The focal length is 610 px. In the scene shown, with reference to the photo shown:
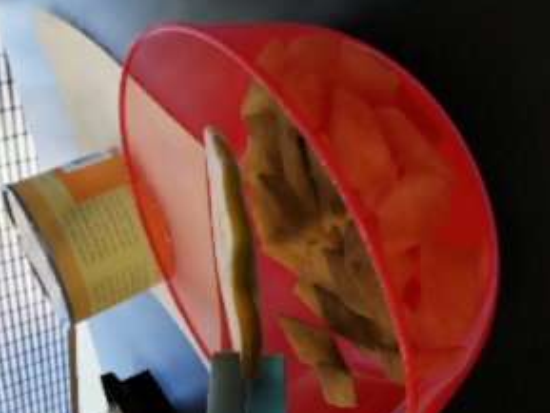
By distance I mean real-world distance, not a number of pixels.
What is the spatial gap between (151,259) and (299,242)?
15.8 centimetres

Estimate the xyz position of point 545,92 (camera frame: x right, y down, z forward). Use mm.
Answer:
(51, -21, 116)

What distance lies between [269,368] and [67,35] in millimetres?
270

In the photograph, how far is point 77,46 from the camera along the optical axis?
1.055 feet

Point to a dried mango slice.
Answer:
(227, 172)

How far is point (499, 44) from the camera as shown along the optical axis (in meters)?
0.120

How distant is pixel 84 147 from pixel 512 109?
313mm

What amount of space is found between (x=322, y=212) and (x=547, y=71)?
68mm

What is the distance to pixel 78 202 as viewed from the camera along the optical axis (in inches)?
11.96

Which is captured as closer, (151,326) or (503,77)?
(503,77)

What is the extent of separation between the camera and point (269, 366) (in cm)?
10.9

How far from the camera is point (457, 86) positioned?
0.435ft

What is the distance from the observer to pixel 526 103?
0.120 m

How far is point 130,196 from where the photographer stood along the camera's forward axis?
12.35 inches

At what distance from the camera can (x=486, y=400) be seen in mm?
165

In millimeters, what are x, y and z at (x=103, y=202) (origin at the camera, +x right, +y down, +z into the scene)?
(-87, -2, 308)
